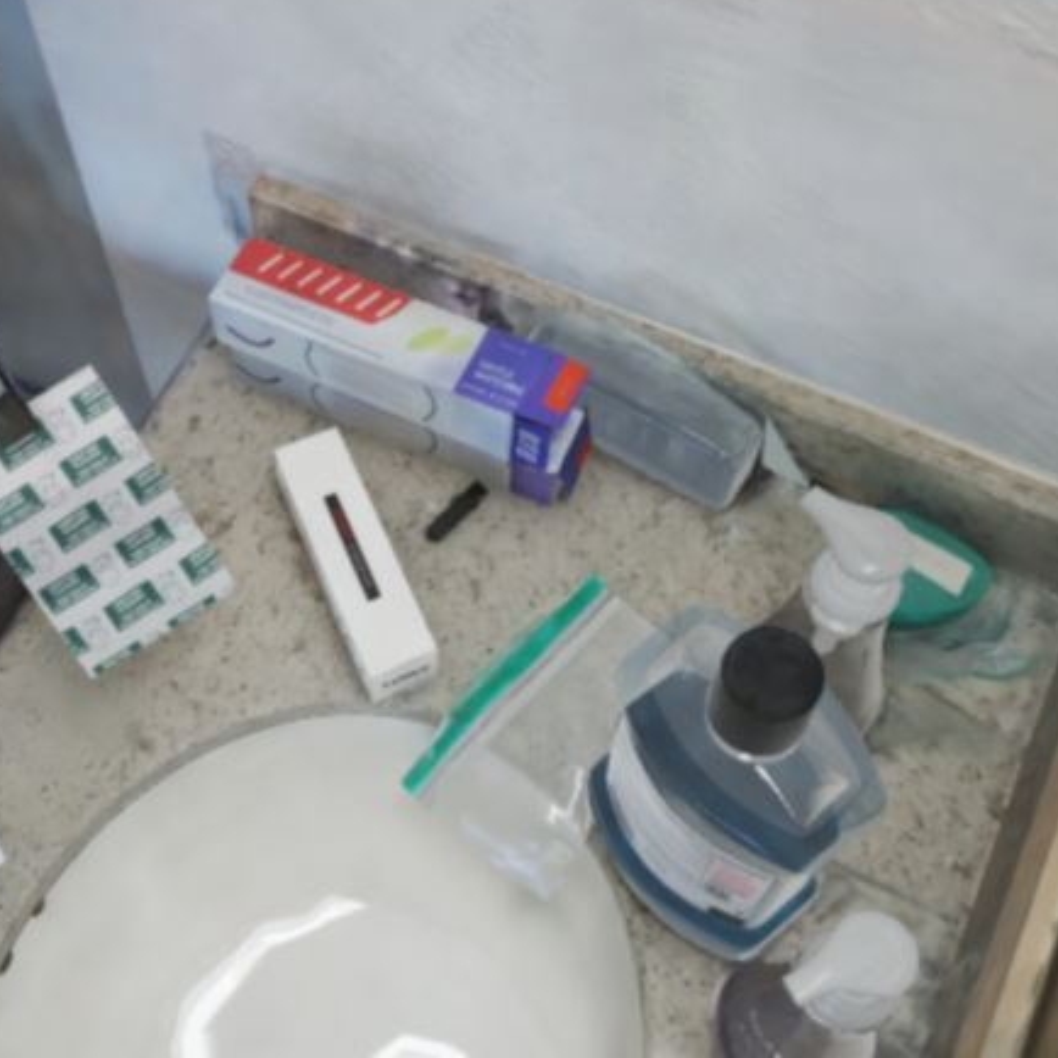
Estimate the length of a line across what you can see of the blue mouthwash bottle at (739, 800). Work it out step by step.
Physical size: about 10.6 cm
Opposite edges: (622, 706), (821, 865)
Size in pixels = sqrt((821 - 622)^2 + (865 - 706)^2) = 255 px
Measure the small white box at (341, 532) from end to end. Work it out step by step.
Physical size: about 16.0 cm
Opposite edges: (302, 439), (408, 687)
Size in pixels = sqrt((408 - 302)^2 + (687 - 439)^2) = 270 px
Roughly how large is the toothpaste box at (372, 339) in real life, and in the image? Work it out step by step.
Physical size: about 22.6 cm
Opposite edges: (224, 275), (577, 429)
Size in pixels = sqrt((577 - 224)^2 + (429 - 275)^2) = 385 px
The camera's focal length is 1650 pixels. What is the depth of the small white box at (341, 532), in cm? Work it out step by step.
Depth = focal length * physical size / size in pixels = 1650 * 16.0 / 270 = 97.8 cm
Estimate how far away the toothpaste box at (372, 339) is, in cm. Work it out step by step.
Depth = focal length * physical size / size in pixels = 1650 * 22.6 / 385 = 96.9 cm
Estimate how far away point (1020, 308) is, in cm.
81.3
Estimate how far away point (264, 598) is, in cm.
97.8
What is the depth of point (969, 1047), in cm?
73.5
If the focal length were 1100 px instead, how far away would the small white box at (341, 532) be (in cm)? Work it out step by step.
Depth = focal length * physical size / size in pixels = 1100 * 16.0 / 270 = 65.2 cm
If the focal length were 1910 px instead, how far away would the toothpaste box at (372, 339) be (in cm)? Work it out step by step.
Depth = focal length * physical size / size in pixels = 1910 * 22.6 / 385 = 112.1 cm
